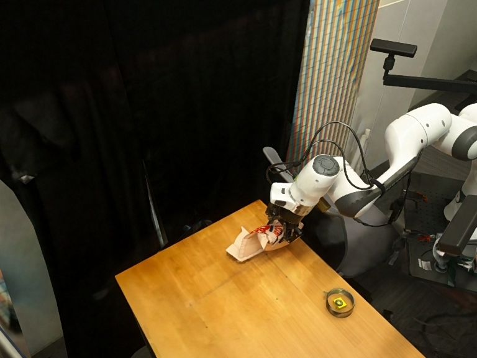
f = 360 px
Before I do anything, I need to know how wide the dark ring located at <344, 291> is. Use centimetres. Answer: 9.0 centimeters wide.
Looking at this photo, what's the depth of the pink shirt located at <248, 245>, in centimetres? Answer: Depth: 119.9 centimeters.
